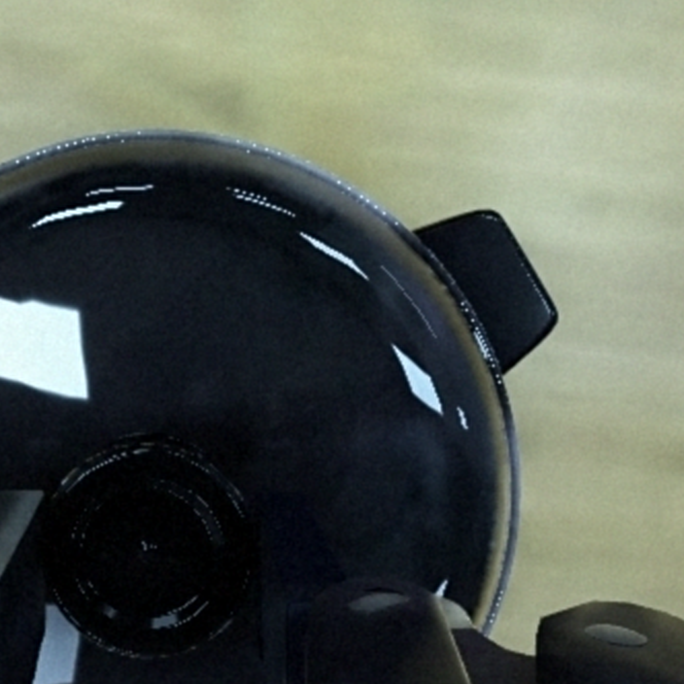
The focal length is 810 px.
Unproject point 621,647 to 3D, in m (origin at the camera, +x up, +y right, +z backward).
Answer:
(-0.024, 0.021, -0.072)

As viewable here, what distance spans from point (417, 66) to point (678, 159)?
0.071m

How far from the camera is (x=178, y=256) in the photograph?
125mm

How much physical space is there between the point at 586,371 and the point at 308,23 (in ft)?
0.378

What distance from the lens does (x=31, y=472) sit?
12.3 centimetres

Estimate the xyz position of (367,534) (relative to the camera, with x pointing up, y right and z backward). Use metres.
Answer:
(-0.030, 0.003, -0.136)

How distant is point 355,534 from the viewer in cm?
13.5

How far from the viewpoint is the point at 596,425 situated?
0.231m

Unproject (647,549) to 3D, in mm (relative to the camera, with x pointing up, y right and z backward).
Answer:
(-53, 76, -237)

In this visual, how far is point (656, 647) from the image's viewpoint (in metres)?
0.072

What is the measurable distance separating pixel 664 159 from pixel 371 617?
7.34 inches

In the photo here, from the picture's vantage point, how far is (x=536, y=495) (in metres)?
0.230

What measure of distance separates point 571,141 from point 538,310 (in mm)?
77

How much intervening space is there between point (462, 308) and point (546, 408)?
0.090m

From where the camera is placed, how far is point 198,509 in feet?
0.371

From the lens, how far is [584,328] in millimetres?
228

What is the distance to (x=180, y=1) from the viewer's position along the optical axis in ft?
0.649
